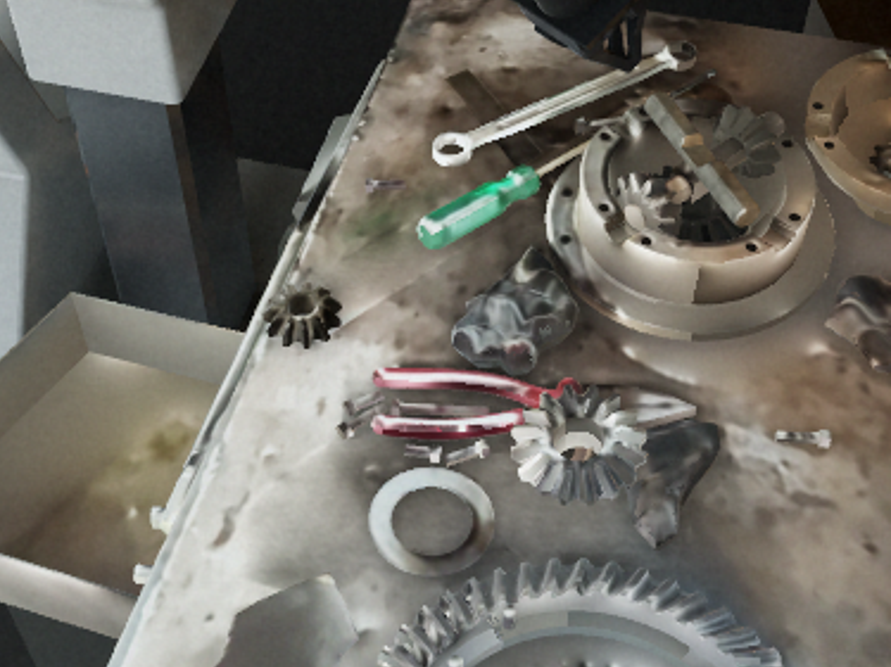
Q: Which is closest to the camera between the red handled pliers at (504, 388) and the ring gear at (706, 646)?
A: The ring gear.
Q: How far away does the crumpled grey rag at (509, 340) sit from the point where this was shot?
A: 1059 mm.
Q: Is the crumpled grey rag at (509, 340)'s width under 140 mm? Answer yes or no.
A: Yes.
Q: Exceeds 60 mm in width: the flat washer at (378, 504)? Answer yes or no.
A: Yes.
